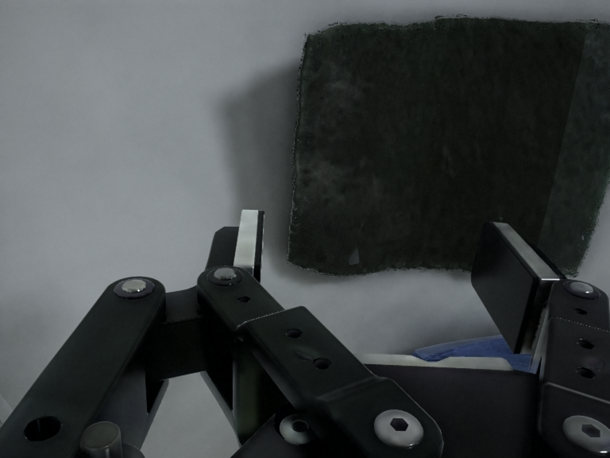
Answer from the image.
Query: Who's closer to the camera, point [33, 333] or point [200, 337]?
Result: Point [200, 337]
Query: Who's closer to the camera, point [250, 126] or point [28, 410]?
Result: Point [28, 410]
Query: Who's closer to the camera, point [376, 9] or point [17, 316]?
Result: Point [376, 9]
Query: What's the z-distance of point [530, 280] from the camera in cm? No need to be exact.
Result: 13 centimeters
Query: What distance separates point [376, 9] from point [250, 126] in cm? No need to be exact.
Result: 7 centimeters
